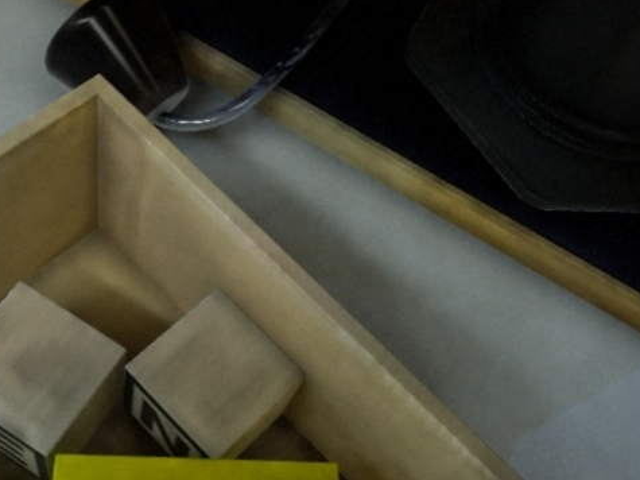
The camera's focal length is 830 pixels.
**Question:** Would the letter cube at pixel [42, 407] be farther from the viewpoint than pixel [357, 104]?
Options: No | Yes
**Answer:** No

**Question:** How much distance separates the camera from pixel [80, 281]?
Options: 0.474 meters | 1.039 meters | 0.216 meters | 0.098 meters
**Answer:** 0.216 meters

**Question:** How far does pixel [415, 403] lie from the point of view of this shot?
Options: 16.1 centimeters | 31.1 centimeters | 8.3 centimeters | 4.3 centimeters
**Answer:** 16.1 centimeters

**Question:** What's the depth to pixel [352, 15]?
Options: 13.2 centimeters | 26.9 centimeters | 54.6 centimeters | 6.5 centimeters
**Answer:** 26.9 centimeters

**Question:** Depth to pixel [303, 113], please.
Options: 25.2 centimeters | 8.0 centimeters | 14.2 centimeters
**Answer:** 25.2 centimeters

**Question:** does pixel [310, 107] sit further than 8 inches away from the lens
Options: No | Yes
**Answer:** Yes

